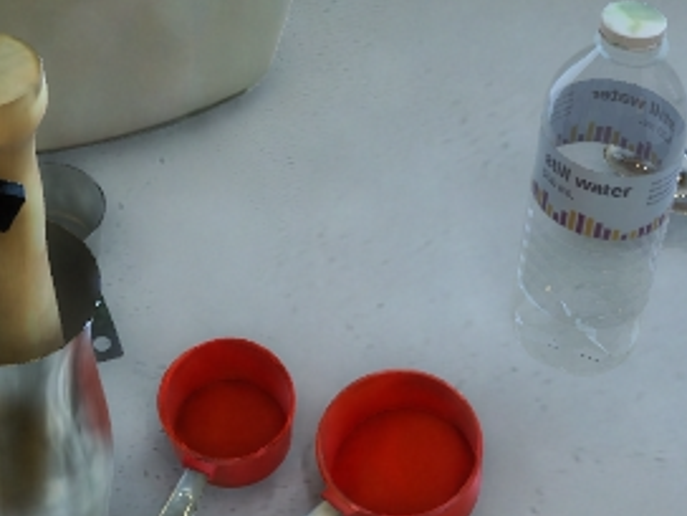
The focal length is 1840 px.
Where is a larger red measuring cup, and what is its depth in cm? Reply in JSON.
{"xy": [428, 441], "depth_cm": 85.3}
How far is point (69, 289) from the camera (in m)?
0.778
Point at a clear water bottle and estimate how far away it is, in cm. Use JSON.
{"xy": [609, 110], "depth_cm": 79.7}
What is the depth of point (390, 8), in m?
1.100
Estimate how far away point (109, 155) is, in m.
1.016
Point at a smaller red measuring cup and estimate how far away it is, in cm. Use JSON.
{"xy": [238, 421], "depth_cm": 87.3}
